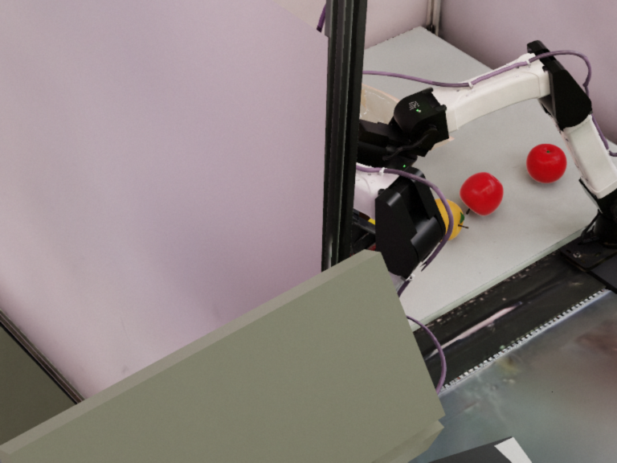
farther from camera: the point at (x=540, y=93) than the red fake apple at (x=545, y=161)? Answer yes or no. No.
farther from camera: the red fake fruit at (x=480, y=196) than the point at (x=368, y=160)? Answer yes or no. Yes.
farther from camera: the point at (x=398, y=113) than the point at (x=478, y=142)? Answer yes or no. No.
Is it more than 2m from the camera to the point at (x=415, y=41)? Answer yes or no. Yes.
